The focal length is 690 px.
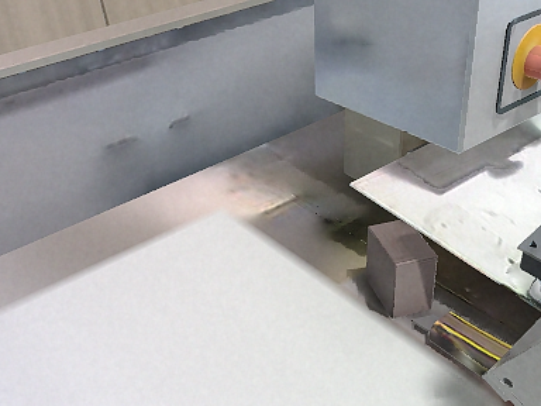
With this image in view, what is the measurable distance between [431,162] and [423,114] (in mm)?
62

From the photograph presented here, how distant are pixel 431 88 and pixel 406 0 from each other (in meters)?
0.069

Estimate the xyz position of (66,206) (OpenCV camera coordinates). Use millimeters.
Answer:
(-316, 5, 1072)

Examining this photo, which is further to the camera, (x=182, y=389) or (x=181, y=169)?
(x=181, y=169)

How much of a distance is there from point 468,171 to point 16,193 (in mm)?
682

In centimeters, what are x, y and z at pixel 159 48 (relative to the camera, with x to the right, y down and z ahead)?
(-17.1, -23.9, 107.0)

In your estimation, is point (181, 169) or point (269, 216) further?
point (181, 169)

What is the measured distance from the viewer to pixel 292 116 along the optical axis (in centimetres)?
130.9

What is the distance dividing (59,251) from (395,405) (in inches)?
12.85

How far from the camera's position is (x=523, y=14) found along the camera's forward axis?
519 mm

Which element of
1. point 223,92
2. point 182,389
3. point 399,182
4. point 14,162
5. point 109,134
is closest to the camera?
point 182,389

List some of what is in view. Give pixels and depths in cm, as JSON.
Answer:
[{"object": "small box", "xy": [389, 255], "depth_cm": 50.7}]

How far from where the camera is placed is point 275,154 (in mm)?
749

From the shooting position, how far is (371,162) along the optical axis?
671mm

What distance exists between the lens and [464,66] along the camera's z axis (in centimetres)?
50.7

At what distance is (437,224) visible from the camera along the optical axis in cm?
53.4

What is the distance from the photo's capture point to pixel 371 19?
0.562m

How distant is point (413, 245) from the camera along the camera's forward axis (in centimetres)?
51.5
